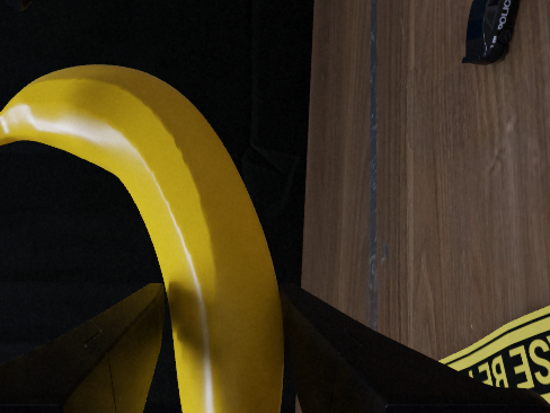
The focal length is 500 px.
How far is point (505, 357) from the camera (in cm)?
29.0
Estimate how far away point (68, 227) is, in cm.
74.9
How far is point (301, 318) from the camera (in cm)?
12.1
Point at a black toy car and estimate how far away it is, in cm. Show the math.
Pixel: (480, 51)
Edge pixels: (472, 2), (513, 12)
Apparent size = sqrt((513 - 472)**2 + (12 - 2)**2) = 42 px
Real size ~ 2.8 cm
Distance from the camera = focal length * real size / apparent size = 500 * 2.8 / 42 = 33.3 cm
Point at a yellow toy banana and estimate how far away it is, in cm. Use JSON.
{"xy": [234, 354], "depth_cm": 13.4}
